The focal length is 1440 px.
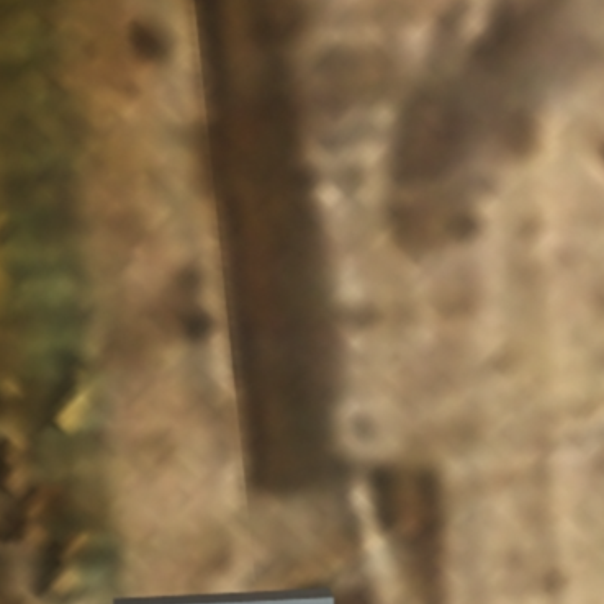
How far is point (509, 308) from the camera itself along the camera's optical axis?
0.603ft

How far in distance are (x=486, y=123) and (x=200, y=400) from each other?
5.0 centimetres

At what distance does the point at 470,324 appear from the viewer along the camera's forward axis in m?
0.184

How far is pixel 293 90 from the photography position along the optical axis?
6.93 inches

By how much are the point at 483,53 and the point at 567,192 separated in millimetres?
20

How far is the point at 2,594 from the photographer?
0.185 metres

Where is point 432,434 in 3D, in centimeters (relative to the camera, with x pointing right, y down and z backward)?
(1.6, 1.7, -18.6)

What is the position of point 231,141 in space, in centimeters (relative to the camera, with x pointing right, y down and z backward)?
(-0.9, -2.0, -17.6)

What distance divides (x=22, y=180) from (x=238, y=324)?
0.106 feet

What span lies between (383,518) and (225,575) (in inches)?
0.85

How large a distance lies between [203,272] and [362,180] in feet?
0.075

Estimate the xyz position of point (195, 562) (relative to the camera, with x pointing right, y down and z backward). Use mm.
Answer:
(-14, 33, -187)

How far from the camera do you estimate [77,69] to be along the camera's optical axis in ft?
0.563

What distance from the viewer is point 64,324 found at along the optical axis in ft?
0.586

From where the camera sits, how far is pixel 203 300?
7.09 inches

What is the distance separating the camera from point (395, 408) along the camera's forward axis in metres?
0.185

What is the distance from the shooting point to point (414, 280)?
7.17 inches

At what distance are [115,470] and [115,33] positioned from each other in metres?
0.055
